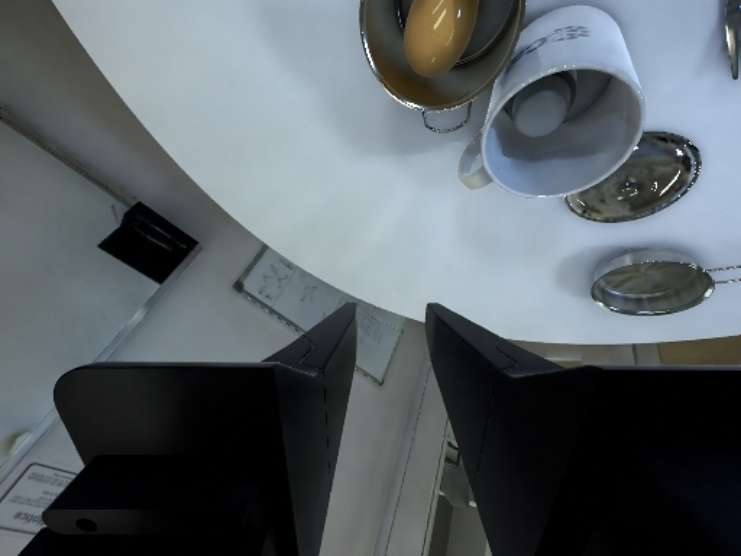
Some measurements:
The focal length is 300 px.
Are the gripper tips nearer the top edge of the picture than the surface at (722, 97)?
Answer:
no
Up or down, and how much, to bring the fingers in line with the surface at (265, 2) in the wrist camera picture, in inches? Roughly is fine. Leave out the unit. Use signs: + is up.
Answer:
7
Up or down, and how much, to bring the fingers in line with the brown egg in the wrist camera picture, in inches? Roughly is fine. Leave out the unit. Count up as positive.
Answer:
5
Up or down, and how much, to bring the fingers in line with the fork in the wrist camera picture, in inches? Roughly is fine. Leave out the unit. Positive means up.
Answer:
5
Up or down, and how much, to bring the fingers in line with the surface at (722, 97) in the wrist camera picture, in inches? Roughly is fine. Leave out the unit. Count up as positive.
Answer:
4
